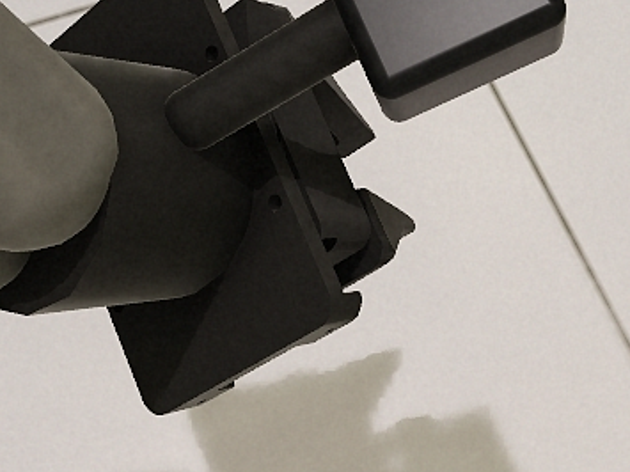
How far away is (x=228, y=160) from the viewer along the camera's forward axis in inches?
9.64

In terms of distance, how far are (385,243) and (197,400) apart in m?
0.061

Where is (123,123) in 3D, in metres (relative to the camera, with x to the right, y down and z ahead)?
(-0.039, -0.023, 0.221)

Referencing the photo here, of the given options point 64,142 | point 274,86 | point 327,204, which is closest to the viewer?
point 64,142

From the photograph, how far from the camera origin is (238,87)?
225mm

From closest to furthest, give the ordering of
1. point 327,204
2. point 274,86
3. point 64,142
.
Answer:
point 64,142
point 274,86
point 327,204

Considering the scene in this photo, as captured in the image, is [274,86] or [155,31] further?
[155,31]

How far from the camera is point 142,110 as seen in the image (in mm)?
228

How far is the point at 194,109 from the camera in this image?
0.752ft

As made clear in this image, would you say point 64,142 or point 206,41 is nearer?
point 64,142

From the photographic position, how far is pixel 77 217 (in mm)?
212

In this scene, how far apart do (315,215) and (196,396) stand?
0.181 ft

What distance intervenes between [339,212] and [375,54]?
0.056 metres

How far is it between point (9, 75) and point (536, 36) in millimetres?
99

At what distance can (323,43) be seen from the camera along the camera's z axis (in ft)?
0.716

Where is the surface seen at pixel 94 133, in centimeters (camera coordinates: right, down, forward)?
(-4.2, -1.9, 20.9)

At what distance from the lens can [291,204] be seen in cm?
24.6

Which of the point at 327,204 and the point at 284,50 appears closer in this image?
the point at 284,50

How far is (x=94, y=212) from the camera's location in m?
0.216

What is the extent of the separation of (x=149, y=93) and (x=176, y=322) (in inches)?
2.43

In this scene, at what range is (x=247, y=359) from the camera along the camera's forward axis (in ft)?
0.835

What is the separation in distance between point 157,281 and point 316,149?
0.054 metres

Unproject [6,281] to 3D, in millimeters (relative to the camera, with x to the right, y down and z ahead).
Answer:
(-64, 10, 229)
